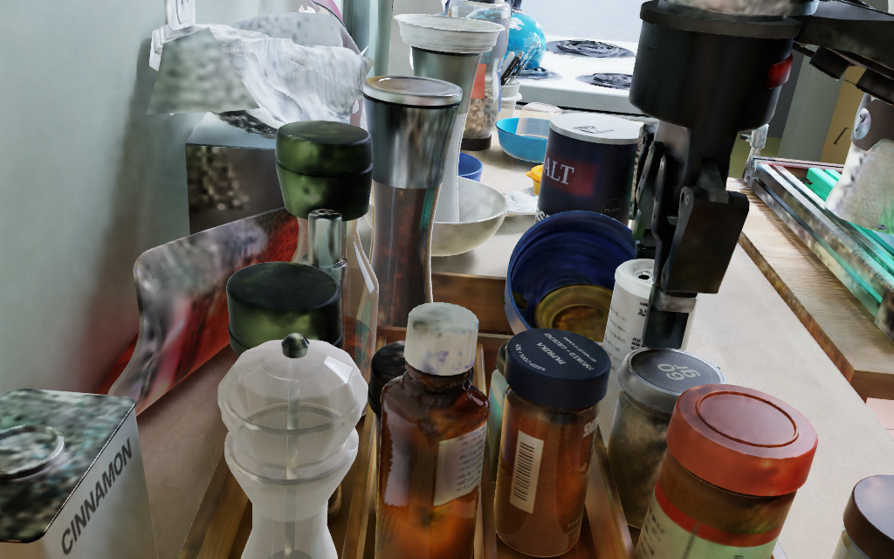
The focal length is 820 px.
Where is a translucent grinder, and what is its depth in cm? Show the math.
Location: (269, 401)
Edge pixels: (224, 445), (357, 445)
Span in pixels = 357 − 224 = 133 px
Real span ≈ 5.3 cm
Depth = focal length × real span ÷ span in pixels = 820 × 5.3 ÷ 133 = 32.7 cm
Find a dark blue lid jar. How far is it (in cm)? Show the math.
Location: (553, 411)
Edge pixels: (534, 556), (561, 330)
Span in pixels = √((561 − 534)² + (556 − 330)²) = 228 px
Real span ≈ 11.3 cm
Depth = focal length × real span ÷ span in pixels = 820 × 11.3 ÷ 228 = 40.6 cm
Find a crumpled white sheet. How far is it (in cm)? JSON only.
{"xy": [305, 81], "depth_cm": 61.8}
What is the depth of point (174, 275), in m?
0.457
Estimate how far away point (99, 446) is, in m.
0.294
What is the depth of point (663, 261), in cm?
42.7
